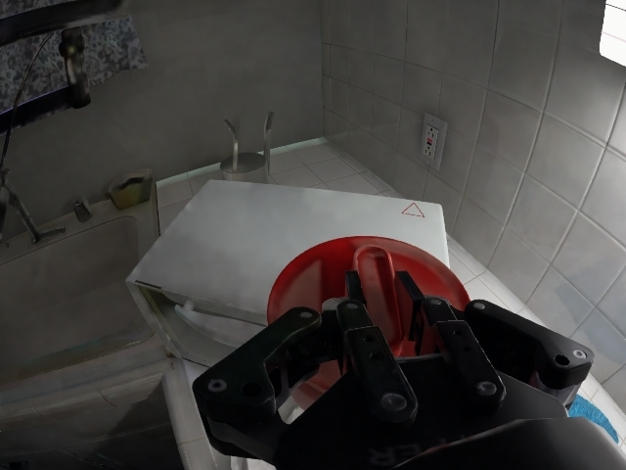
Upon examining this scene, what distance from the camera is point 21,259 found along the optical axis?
2.096 ft

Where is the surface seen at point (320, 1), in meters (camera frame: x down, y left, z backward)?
(-0.694, -0.022, -0.764)

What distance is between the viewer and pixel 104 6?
234mm

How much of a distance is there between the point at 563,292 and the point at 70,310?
120.7 cm

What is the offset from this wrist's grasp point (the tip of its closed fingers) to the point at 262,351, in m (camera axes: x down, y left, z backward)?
(0.007, 0.050, 0.074)

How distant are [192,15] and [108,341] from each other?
0.789 metres

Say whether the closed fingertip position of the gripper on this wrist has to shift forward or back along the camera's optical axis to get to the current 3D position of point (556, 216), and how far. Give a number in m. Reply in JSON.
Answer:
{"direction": "forward", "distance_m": 0.223}

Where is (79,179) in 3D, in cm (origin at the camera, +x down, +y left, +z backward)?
(-16.4, 69.3, -75.3)

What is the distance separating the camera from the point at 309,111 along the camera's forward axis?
98.4 cm

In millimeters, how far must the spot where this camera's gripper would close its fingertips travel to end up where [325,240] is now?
193

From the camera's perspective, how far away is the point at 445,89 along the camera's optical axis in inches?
20.44

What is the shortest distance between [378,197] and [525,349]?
0.344 m

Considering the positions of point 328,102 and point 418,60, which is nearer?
point 418,60

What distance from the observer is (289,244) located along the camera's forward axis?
0.356 metres

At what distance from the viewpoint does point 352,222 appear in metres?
0.383

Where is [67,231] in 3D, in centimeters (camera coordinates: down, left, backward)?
(-1.0, 69.1, -70.2)

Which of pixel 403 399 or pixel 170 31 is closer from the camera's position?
pixel 403 399

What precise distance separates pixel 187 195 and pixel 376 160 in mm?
522

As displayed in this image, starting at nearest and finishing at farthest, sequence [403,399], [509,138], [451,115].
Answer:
1. [403,399]
2. [509,138]
3. [451,115]

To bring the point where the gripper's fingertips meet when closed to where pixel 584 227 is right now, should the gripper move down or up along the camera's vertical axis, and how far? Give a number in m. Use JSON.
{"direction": "up", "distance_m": 0.040}

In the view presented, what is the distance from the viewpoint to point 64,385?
0.378 m

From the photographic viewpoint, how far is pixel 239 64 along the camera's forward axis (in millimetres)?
792

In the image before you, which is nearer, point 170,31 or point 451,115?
point 451,115

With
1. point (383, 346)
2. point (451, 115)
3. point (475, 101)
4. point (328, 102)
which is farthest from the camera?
point (328, 102)

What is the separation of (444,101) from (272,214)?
0.404 metres

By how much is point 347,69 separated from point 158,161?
60.8cm

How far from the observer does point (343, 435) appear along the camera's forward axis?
0.209 feet
